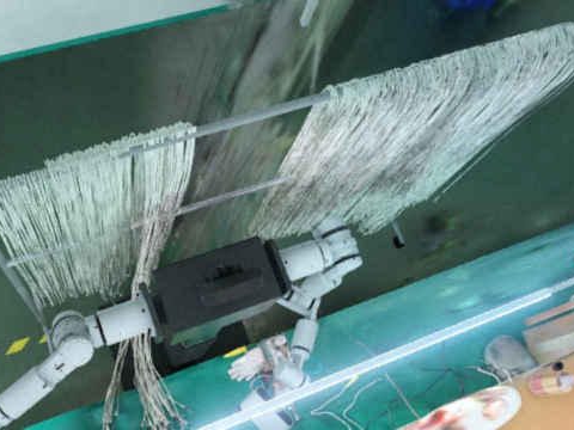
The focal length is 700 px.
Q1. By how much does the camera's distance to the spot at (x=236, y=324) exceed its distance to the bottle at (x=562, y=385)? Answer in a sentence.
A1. Seen from the camera, the spot at (x=236, y=324) lies further off than the bottle at (x=562, y=385) by about 0.93 meters.

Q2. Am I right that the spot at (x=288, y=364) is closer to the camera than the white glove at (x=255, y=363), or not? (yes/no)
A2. yes

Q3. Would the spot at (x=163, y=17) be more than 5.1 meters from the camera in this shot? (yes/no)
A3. no

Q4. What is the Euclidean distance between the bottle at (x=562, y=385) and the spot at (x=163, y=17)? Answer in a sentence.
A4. The direct distance between the bottle at (x=562, y=385) and the spot at (x=163, y=17) works out to 2.10 meters.

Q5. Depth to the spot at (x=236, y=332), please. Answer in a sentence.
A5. The spot at (x=236, y=332) sits 3.09 meters from the camera.

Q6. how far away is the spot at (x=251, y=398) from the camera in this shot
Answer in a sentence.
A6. The estimated depth of the spot at (x=251, y=398) from the camera is 2.24 meters.

